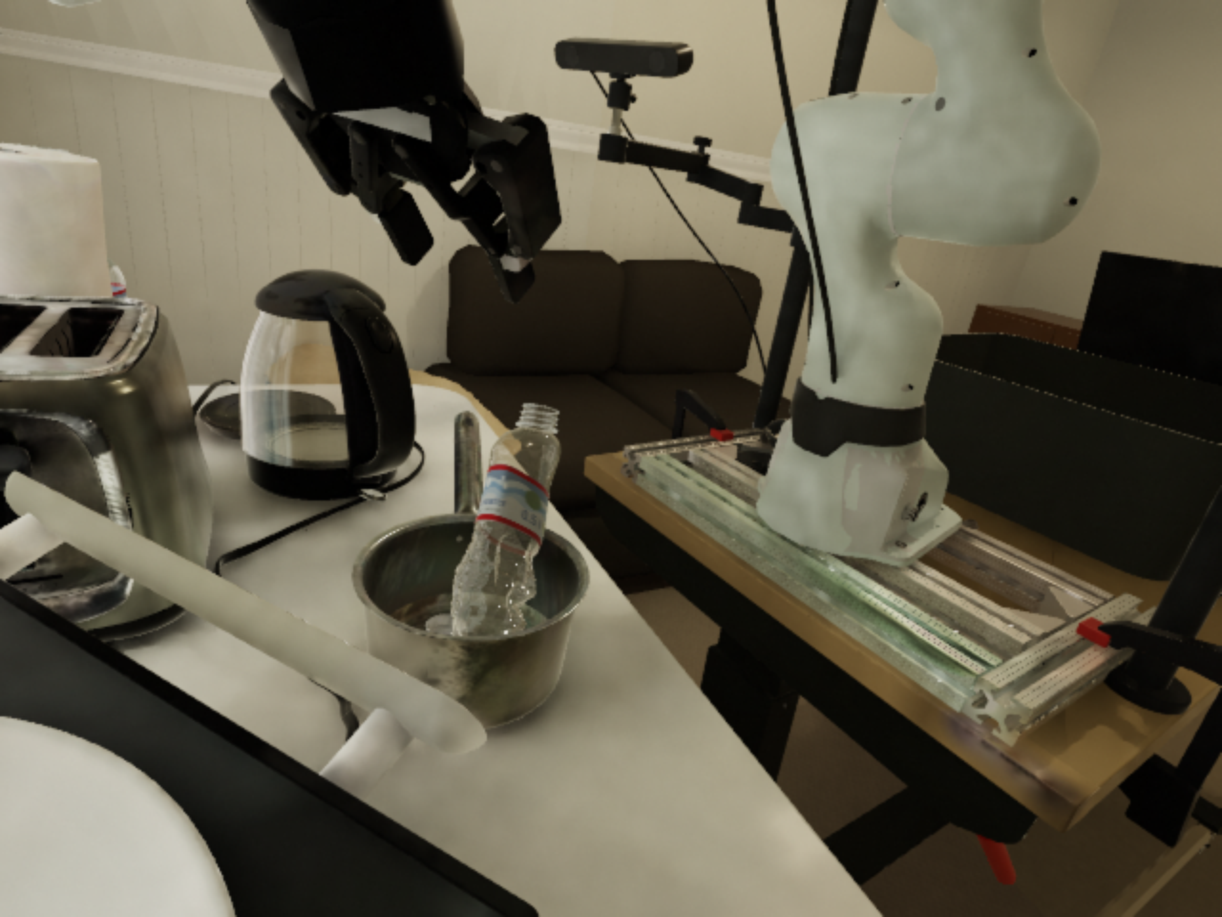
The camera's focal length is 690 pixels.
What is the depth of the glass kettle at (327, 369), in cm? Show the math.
Real size ≈ 22.0 cm
Edges: (327, 269), (327, 500)
Size in the image = 500 - 269 = 231 px
Depth = focal length × real size / size in the image = 690 × 22.0 / 231 = 65.7 cm
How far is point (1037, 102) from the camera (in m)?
0.48
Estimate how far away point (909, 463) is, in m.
0.63
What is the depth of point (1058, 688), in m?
0.50
